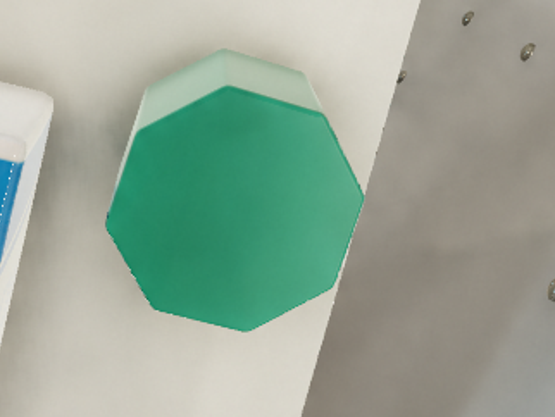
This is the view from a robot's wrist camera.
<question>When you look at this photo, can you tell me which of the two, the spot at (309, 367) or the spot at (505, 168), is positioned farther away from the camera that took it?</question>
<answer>The spot at (505, 168)</answer>
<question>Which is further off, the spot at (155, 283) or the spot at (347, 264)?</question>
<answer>The spot at (347, 264)</answer>
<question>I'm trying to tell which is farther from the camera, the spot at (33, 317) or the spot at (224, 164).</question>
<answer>The spot at (33, 317)</answer>
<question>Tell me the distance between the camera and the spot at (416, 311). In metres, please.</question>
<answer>Roughly 0.371 meters</answer>
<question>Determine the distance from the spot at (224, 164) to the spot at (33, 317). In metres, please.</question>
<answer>Roughly 0.065 meters</answer>
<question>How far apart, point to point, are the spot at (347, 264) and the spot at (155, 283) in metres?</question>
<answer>Roughly 0.268 meters</answer>
